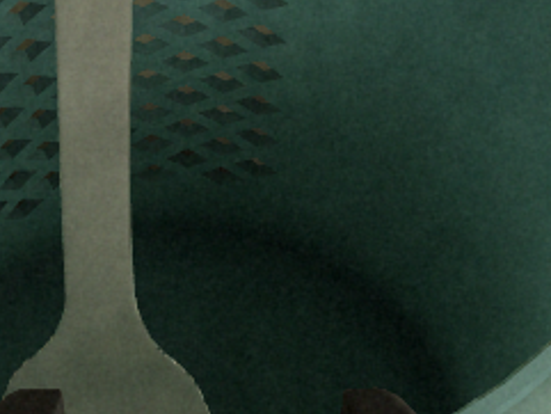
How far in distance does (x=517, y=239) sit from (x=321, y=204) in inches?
1.79

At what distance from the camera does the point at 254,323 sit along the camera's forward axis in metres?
0.248

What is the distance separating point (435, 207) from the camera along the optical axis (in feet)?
0.730

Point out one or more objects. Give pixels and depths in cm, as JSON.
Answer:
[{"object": "white fork", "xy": [113, 401], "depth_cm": 20.7}]

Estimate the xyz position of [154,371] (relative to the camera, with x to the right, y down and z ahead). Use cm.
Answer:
(-1.4, 1.9, 20.3)

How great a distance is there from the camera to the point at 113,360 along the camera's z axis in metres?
0.202

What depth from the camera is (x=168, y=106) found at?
23.2 cm

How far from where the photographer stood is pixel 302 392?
0.243 metres

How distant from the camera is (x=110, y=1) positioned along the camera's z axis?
17.7cm

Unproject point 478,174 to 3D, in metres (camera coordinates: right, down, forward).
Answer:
(0.024, -0.004, 0.208)

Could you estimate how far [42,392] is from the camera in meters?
0.100

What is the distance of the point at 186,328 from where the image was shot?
24.7 cm
